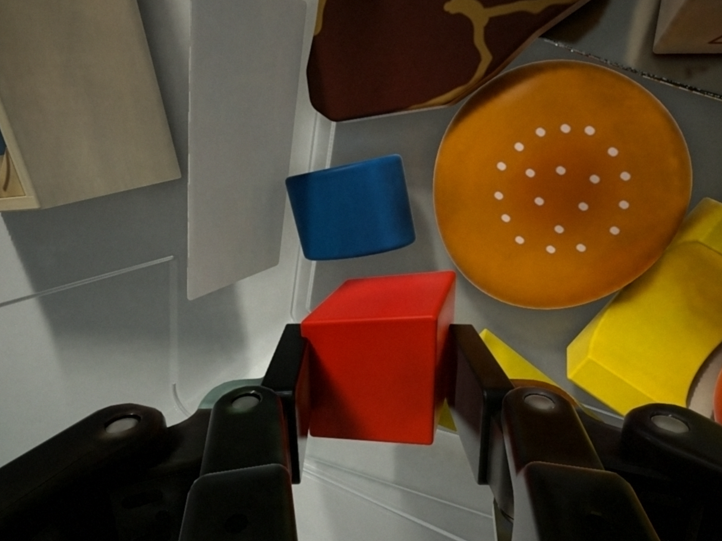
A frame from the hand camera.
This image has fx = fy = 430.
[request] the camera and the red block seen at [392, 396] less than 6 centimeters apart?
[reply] no
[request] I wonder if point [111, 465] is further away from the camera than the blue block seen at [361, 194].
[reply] no
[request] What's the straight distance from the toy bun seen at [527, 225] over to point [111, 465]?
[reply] 112 millimeters
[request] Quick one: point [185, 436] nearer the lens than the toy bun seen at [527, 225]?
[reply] yes
